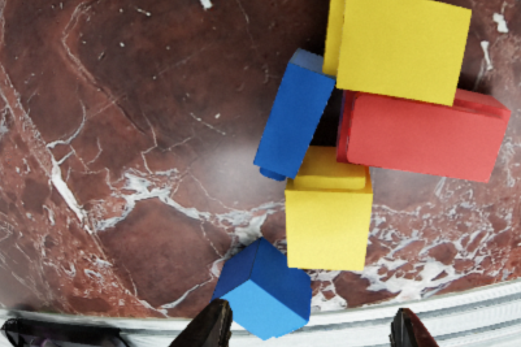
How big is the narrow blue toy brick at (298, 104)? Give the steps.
Physical span ≈ 4.9 cm
Edges: (271, 179), (318, 54)
Span in the image = √((318 − 271)² + (179 − 54)²) = 134 px
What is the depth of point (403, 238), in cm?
17.1
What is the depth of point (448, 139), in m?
0.118
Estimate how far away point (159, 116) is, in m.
0.149
